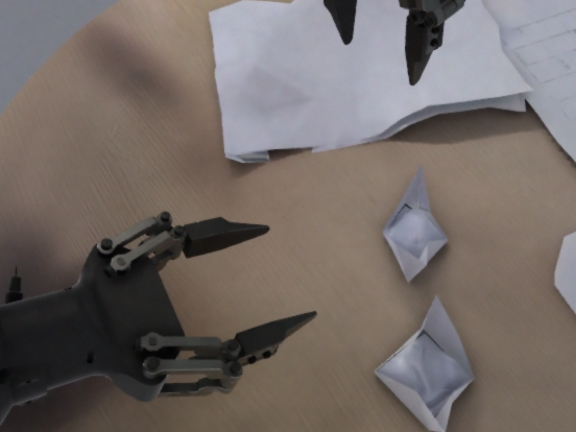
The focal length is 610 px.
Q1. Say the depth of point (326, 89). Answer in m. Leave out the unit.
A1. 0.601

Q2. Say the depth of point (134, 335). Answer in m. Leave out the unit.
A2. 0.330

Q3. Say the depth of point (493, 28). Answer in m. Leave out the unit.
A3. 0.630

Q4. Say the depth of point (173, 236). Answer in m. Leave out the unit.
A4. 0.378

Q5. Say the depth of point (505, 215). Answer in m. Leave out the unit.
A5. 0.534

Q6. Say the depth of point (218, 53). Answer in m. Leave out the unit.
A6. 0.630

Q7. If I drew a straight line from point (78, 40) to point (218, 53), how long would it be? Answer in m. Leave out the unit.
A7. 0.160

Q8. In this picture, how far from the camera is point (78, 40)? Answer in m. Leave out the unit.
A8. 0.659

